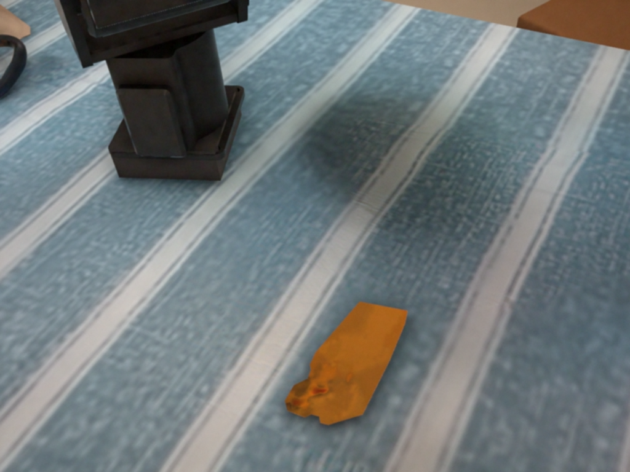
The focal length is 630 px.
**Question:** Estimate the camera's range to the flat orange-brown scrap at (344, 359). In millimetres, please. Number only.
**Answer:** 263

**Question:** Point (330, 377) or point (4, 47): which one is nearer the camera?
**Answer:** point (330, 377)

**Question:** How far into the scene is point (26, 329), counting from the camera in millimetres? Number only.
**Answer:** 288

